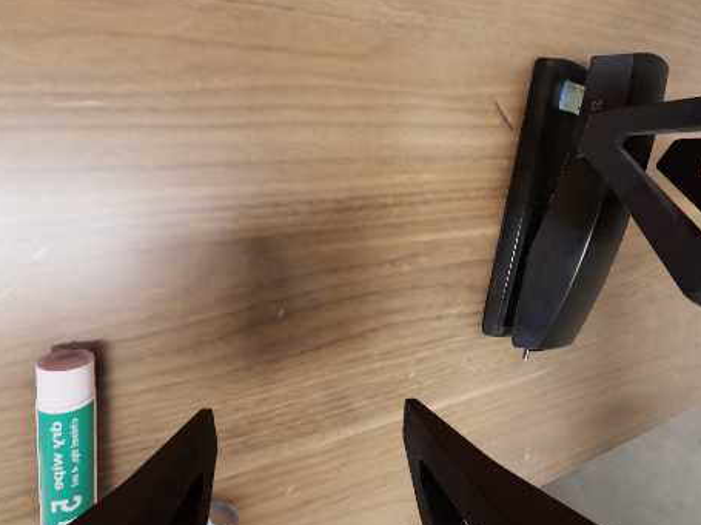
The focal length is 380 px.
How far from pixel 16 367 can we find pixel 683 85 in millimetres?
416

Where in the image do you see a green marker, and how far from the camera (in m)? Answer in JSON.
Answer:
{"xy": [71, 408], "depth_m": 0.121}

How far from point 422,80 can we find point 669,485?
0.887 m

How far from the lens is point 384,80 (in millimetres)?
168

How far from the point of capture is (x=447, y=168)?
19.9 centimetres

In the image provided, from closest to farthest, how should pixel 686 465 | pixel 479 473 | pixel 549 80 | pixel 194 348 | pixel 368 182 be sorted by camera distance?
1. pixel 479 473
2. pixel 194 348
3. pixel 368 182
4. pixel 549 80
5. pixel 686 465

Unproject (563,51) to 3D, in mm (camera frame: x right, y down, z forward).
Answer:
(116, -117, 219)

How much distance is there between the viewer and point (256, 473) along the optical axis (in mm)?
187

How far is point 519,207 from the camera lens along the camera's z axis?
0.217m

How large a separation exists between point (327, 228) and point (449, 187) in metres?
0.072

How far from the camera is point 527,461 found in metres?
0.308

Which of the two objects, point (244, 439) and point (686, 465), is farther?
point (686, 465)

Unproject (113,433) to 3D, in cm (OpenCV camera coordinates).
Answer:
(-9.7, 6.9, 14.7)

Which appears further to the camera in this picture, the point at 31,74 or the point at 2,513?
the point at 2,513

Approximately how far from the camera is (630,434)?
1.265 ft

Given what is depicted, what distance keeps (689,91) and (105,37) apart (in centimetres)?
36.6

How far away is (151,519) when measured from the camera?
0.204 feet

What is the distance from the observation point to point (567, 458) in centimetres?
33.8
